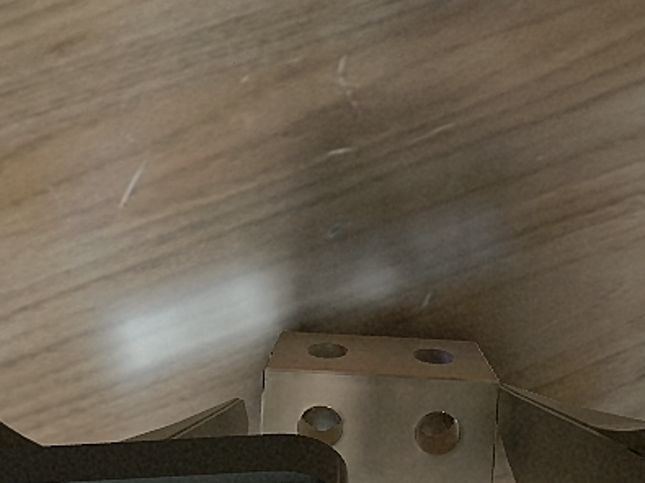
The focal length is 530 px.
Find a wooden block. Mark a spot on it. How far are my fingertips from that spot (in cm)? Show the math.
Where the fingertips would meet: pixel (370, 403), depth ≈ 15.5 cm
Wooden block: pixel (338, 397), depth ≈ 13.5 cm
Forward = object depth − fingertip depth = 13.5 − 15.5 = -2.0 cm
Right of the fingertips ≈ -0.8 cm
Down from the fingertips ≈ -1.0 cm
Distance = √(forward² + right² + down²) = √((-2.0)² + (-0.8)² + (-1.0)²) = 2.4 cm
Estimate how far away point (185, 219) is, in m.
0.16
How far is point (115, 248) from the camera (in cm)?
16.3
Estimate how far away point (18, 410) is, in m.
0.17
